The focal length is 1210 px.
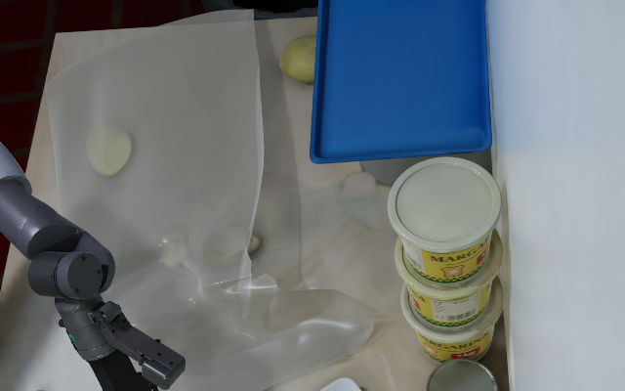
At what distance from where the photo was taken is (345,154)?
1743mm

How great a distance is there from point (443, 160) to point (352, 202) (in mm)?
400

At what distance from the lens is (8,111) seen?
10.738ft

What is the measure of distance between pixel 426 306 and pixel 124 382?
15.97 inches

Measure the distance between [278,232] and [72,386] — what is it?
39.1cm

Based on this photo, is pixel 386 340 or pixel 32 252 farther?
pixel 386 340

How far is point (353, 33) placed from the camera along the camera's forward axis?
188.1 cm

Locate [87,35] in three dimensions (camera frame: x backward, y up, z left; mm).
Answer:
(-2208, 291, 411)

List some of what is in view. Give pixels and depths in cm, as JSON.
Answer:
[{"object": "margarine tub", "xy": [435, 238], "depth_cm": 146.1}]

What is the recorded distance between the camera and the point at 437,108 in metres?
1.771

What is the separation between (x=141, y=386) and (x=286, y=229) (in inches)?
16.07

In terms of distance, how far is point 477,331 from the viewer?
162.0 cm

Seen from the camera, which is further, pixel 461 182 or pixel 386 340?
pixel 386 340

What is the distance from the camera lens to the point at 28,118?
3.248 metres

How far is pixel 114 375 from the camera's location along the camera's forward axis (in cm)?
155.5

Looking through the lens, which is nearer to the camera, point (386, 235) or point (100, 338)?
point (100, 338)

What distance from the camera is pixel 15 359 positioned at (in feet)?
5.973

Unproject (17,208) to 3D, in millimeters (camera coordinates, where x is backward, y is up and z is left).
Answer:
(-1534, -17, 374)
